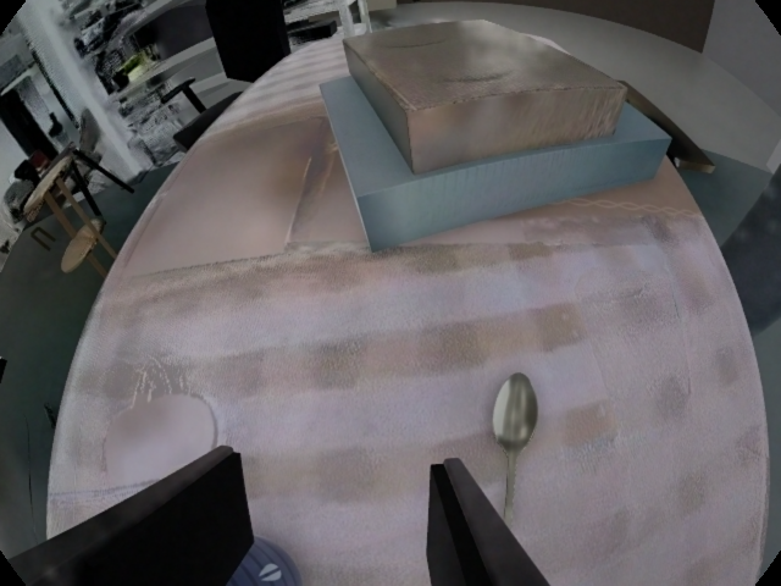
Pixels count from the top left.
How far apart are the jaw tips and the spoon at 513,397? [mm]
133 mm
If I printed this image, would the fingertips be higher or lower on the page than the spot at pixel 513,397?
lower
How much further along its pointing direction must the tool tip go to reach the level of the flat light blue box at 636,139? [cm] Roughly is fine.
12 cm
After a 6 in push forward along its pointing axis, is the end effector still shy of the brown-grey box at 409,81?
nope
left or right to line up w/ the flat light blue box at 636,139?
right
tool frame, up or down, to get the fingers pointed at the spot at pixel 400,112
up
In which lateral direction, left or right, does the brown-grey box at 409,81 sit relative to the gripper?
right
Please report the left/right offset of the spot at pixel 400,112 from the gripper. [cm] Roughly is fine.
2 cm right
